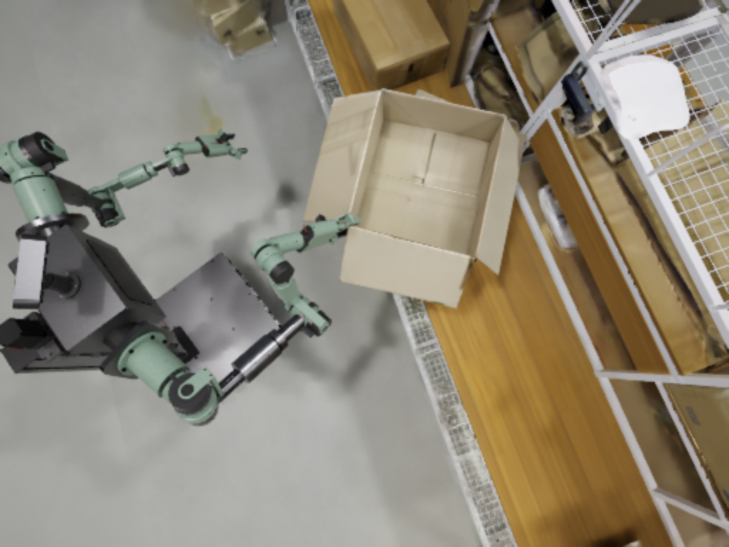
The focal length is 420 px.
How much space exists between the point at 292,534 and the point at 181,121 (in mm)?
2511

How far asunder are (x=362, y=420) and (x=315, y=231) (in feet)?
5.101

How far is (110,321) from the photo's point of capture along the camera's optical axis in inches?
39.61

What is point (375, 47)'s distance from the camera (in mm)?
1667

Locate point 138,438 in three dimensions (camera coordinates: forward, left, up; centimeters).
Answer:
(226.8, 122.9, -89.5)

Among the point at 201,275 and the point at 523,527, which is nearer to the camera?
the point at 523,527

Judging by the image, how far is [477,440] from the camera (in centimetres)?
154.0

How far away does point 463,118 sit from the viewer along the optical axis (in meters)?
1.329

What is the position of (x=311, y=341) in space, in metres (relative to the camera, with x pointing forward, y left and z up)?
(2.396, 0.307, -0.389)

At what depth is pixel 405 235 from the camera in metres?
1.378

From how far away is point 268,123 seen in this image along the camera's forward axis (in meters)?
2.665

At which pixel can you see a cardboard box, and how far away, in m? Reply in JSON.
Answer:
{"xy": [440, 171], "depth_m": 1.409}

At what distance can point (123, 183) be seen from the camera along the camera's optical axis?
4.948 feet

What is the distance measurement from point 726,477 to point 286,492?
6.180ft

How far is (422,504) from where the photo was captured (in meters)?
2.236

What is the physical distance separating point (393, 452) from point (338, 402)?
405 millimetres

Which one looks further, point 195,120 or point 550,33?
point 195,120

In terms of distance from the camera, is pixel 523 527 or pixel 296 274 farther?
pixel 296 274

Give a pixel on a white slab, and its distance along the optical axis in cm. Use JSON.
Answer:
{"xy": [641, 107], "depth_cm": 109.5}
